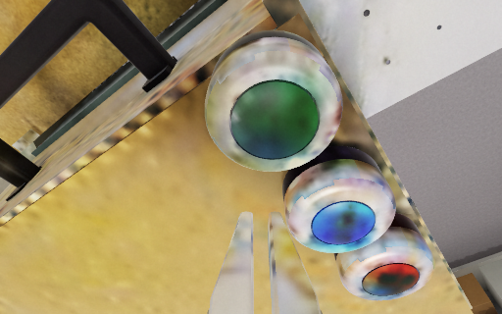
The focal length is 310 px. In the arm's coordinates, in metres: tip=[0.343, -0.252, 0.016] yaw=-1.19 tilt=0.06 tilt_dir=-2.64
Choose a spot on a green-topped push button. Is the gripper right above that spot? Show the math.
Green-topped push button: pixel (252, 66)
Where the gripper would land: (258, 169)
Error right in the image: about -0.003 m
Error up in the image: about 0.059 m
Image right, in the arm's axes = (cos(yaw), sin(yaw)) = (cos(-1.19), sin(-1.19)) = (0.372, -0.928)
Image up, in the arm's axes = (-sin(yaw), cos(yaw)) = (0.928, 0.372)
Move = error right * image right + error up * image up = -0.003 * (0.372, -0.928) + 0.059 * (0.928, 0.372) = (0.054, 0.025) m
Goal = tip + move = (0.343, -0.252) + (0.054, 0.025) = (0.397, -0.227) m
Length of the move = sqrt(0.054^2 + 0.025^2) = 0.060 m
Lined up (within 0.02 m)? 0.060 >= 0.02, so no
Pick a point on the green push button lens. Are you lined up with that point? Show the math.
Green push button lens: pixel (275, 131)
Where the gripper would land: (258, 169)
Error right in the image: about 0.008 m
Error up in the image: about 0.028 m
Image right, in the arm's axes = (cos(yaw), sin(yaw)) = (cos(-1.19), sin(-1.19)) = (0.372, -0.928)
Image up, in the arm's axes = (-sin(yaw), cos(yaw)) = (0.928, 0.372)
Move = error right * image right + error up * image up = 0.008 * (0.372, -0.928) + 0.028 * (0.928, 0.372) = (0.029, 0.003) m
Goal = tip + move = (0.343, -0.252) + (0.029, 0.003) = (0.372, -0.249) m
Length of the move = sqrt(0.029^2 + 0.003^2) = 0.029 m
Lined up (within 0.02 m)? 0.029 >= 0.02, so no
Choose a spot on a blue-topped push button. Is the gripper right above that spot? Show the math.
Blue-topped push button: pixel (331, 170)
Where the gripper would land: (258, 169)
Error right in the image: about 0.045 m
Error up in the image: about -0.008 m
Image right, in the arm's axes = (cos(yaw), sin(yaw)) = (cos(-1.19), sin(-1.19)) = (0.372, -0.928)
Image up, in the arm's axes = (-sin(yaw), cos(yaw)) = (0.928, 0.372)
Move = error right * image right + error up * image up = 0.045 * (0.372, -0.928) + (-0.008) * (0.928, 0.372) = (0.009, -0.045) m
Goal = tip + move = (0.343, -0.252) + (0.009, -0.045) = (0.352, -0.297) m
Length of the move = sqrt(0.009^2 + (-0.045)^2) = 0.046 m
Lined up (within 0.02 m)? 0.046 >= 0.02, so no
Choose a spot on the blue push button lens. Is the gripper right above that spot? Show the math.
Blue push button lens: pixel (336, 218)
Where the gripper would land: (258, 169)
Error right in the image: about 0.049 m
Error up in the image: about -0.035 m
Image right, in the arm's axes = (cos(yaw), sin(yaw)) = (cos(-1.19), sin(-1.19)) = (0.372, -0.928)
Image up, in the arm's axes = (-sin(yaw), cos(yaw)) = (0.928, 0.372)
Move = error right * image right + error up * image up = 0.049 * (0.372, -0.928) + (-0.035) * (0.928, 0.372) = (-0.014, -0.058) m
Goal = tip + move = (0.343, -0.252) + (-0.014, -0.058) = (0.329, -0.310) m
Length of the move = sqrt((-0.014)^2 + (-0.058)^2) = 0.060 m
Lined up (within 0.02 m)? 0.060 >= 0.02, so no
